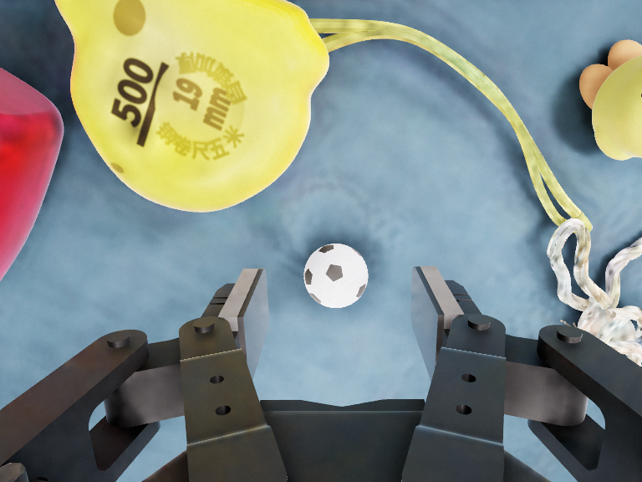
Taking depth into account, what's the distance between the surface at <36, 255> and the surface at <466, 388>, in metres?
0.171 metres
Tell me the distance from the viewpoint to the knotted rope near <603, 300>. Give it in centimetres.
17.5 centimetres
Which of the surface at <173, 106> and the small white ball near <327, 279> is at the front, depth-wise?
the surface at <173, 106>
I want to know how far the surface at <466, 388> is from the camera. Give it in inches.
3.2 inches
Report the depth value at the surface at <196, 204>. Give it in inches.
5.6 inches
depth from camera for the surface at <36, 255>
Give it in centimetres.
18.5 centimetres
